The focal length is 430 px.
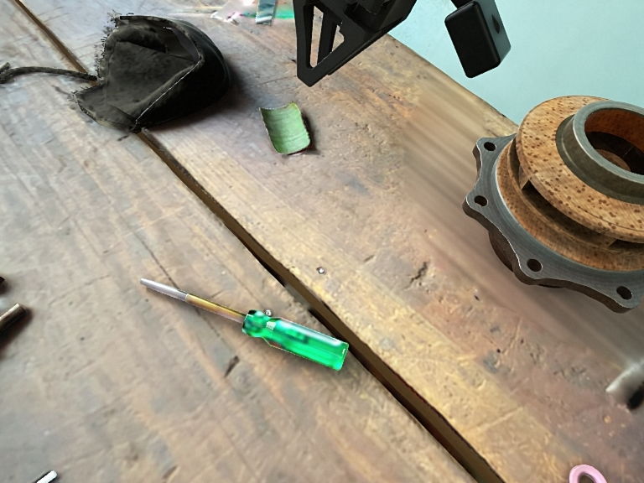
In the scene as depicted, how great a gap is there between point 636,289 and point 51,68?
627 millimetres

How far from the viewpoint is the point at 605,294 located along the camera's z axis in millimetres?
318

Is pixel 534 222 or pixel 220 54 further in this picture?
pixel 220 54

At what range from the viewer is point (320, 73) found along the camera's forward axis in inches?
12.94

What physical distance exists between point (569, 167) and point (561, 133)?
0.107ft

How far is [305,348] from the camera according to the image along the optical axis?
330 millimetres

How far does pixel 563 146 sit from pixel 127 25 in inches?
19.89

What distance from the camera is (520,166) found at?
0.34 meters

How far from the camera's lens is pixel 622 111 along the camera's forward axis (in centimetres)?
32.4

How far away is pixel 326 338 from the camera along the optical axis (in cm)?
33.4

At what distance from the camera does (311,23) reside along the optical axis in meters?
0.31

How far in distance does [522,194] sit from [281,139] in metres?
0.26

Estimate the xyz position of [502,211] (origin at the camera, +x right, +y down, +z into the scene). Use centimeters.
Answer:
(14.7, -2.4, 34.8)

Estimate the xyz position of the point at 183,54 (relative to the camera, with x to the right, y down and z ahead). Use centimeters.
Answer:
(-16.9, -22.7, 52.1)

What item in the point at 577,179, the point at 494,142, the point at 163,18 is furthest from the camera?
the point at 163,18

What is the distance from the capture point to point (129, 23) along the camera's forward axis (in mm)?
535

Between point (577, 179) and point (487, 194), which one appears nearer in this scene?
point (577, 179)
